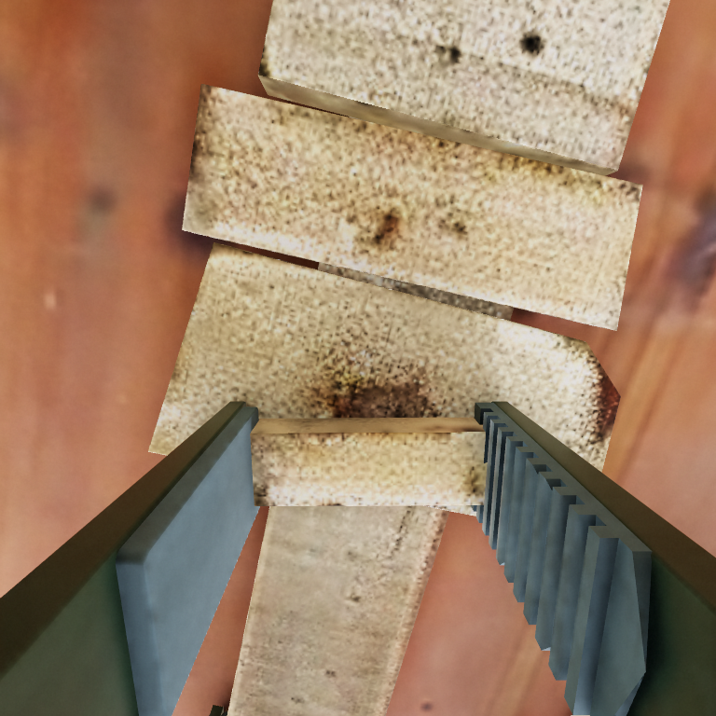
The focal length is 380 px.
What distance is the point at 404,407 from the camera at?
1) 86 mm 2) 144 mm
1

Taking the point at 246,461 as the closer one, how much farther is the point at 432,557?
1) 56 mm 2) 31 mm
2

From where the camera is, is the point at 656,651 the more distant one compared to the narrow long wooden block @ 265,182?
1) Yes 2) No
2

i need the depth for the small thin wooden block @ 454,456
1) 37 mm 2) 340 mm 3) 77 mm 4) 162 mm
3

Tell me the distance between the camera and the point at 578,372.
1) 84 mm 2) 119 mm
1

depth of the point at 458,328
1) 178 mm 2) 38 mm 3) 82 mm 4) 18 mm
3

Distance from camera to the point at 254,188: does it exceed 180 mm?
1) No 2) Yes
1

